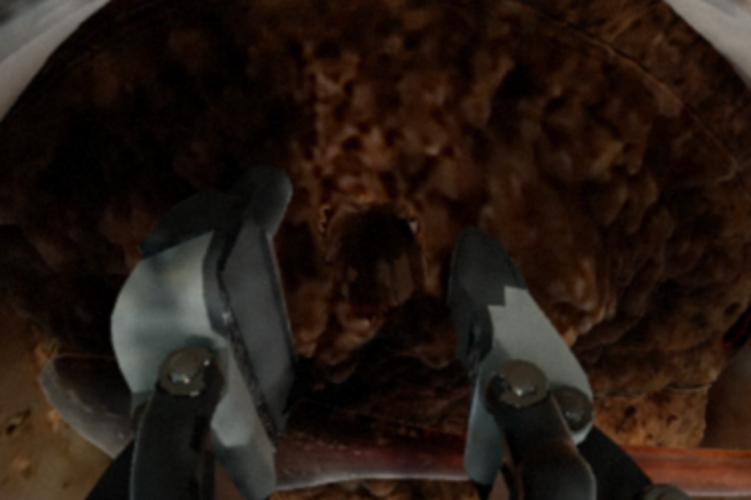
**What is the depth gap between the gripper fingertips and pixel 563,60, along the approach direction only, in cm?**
Approx. 1.5 centimeters

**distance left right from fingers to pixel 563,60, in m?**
0.044 meters to the right

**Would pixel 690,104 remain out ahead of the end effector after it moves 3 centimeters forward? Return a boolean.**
False

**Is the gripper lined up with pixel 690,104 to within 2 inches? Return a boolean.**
False

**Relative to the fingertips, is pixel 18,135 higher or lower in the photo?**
Higher

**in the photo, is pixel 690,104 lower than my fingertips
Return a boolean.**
False

